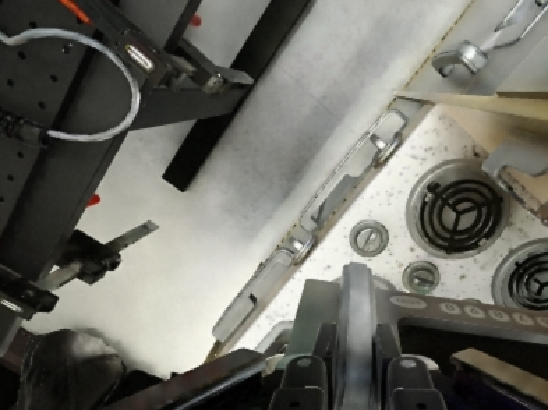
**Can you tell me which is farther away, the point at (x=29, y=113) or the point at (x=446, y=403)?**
point at (x=29, y=113)

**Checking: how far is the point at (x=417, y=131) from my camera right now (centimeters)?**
44.2

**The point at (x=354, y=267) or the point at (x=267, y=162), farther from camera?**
point at (x=267, y=162)

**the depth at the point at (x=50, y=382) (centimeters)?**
113.8

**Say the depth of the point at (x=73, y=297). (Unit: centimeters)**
134.8

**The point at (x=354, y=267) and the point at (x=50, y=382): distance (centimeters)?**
122.9

